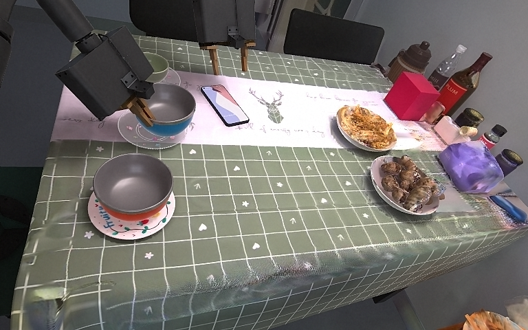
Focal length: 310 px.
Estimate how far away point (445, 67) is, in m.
1.078
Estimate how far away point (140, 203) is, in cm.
54.1
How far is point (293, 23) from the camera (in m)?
1.126
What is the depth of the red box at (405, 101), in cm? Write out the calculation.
Physical size ~ 15.1 cm
Edge pixels: (395, 114), (425, 78)
Size in pixels = sqrt((425 - 395)**2 + (114 - 78)**2) = 47 px
Distance = focal length * physical size / size in pixels = 310 * 15.1 / 47 = 99.6 cm
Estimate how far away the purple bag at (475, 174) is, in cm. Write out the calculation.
Physical size ~ 15.9 cm
Edge pixels: (458, 143), (486, 192)
Size in pixels = sqrt((486 - 458)**2 + (192 - 143)**2) = 56 px
Distance = focal length * physical size / size in pixels = 310 * 15.9 / 56 = 88.0 cm
